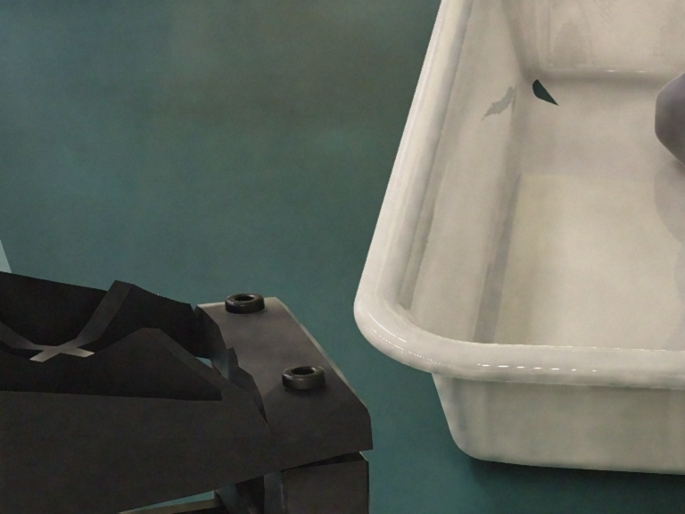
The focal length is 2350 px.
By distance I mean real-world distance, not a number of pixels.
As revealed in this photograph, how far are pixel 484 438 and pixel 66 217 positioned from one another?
18.9 cm

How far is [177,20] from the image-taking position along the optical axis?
82.1 centimetres

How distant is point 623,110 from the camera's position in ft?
2.389

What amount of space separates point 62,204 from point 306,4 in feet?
0.590

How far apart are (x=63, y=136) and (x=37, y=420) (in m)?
0.495

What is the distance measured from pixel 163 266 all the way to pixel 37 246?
0.128 ft

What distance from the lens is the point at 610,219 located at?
2.146ft

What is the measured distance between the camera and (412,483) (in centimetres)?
53.7

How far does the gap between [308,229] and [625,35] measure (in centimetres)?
14.6

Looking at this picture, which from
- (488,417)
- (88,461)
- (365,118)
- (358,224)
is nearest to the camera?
(88,461)

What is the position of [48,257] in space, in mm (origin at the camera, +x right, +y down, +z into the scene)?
(-82, 0, 650)

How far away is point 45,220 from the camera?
26.47 inches

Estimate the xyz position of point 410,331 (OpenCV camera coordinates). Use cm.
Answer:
(1.5, 1.6, 50.9)

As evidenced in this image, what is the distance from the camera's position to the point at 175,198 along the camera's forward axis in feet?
2.243

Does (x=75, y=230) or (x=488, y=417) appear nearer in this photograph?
(x=488, y=417)

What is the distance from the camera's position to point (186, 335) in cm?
28.7

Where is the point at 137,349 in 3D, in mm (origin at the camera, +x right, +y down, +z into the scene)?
(-23, 10, 260)

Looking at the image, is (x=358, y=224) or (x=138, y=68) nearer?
(x=358, y=224)

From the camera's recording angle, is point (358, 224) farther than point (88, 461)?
Yes

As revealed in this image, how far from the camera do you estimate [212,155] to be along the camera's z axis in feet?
2.334

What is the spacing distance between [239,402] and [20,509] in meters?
0.028

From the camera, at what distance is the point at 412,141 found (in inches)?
23.74

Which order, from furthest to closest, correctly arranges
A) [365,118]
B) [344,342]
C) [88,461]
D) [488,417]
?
[365,118], [344,342], [488,417], [88,461]
